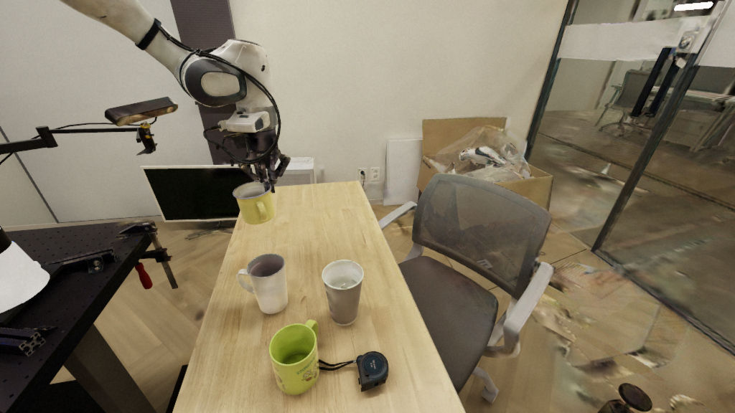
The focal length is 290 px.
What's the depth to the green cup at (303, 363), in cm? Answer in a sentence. The depth of the green cup at (303, 363) is 49.9 centimetres.
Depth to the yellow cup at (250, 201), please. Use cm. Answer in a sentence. The yellow cup at (250, 201) has a depth from the camera of 71.5 centimetres.
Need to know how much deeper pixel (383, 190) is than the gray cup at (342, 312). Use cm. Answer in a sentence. From the camera, pixel (383, 190) is more distant than the gray cup at (342, 312) by 185.9 centimetres.
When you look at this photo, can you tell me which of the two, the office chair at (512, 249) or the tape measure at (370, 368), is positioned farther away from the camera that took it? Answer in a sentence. Of the office chair at (512, 249) and the tape measure at (370, 368), the one with the larger depth is the office chair.
